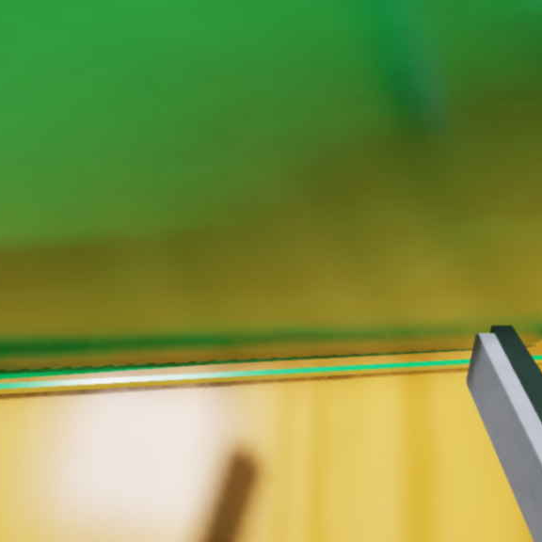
The spot at pixel (406, 511), left of the hand or right of it? Answer: Right.
The spot at pixel (482, 171), left of the hand or right of it? Answer: Right.
The spot at pixel (316, 523), left of the hand or right of it? Answer: Right.
How much does the wrist need to advance for the fingertips to be even with the spot at pixel (316, 523)? (in m) Answer: 0.027 m.
Looking at the wrist camera feed, what's the up/down separation between the spot at pixel (316, 523) and the gripper's pointing line? (in m) Answer: Down 0.076 m.
Report the depth value at the spot at pixel (482, 171). (in m) Answer: 0.125 m.
I need the approach-axis distance from the fingertips to the spot at pixel (406, 511). (in m) Answer: 0.035 m.
